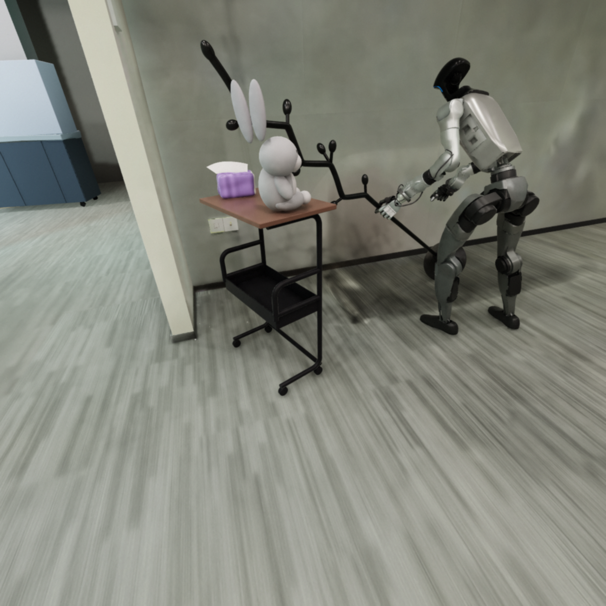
[INFO] straight-line distance the purple tissue pack at [242, 179] to the black clothes rack at [325, 164]: 1 ft
[INFO] straight-line distance the spot at pixel [492, 173] to the side table at [283, 297]: 3 ft
[INFO] straight-line distance the spot at pixel [511, 228] to the spot at pixel [314, 307]: 3 ft
[INFO] straight-line distance the spot at pixel [262, 257] to the spot at pixel [499, 268]: 4 ft
[INFO] straight-line distance the spot at pixel [285, 288] to the spot at pixel [321, 353]: 1 ft
[INFO] estimated depth of the black clothes rack at [325, 164]: 4 ft
[INFO] depth to the side table at [283, 297]: 4 ft
[INFO] the purple tissue pack at [242, 179] camera depth: 4 ft
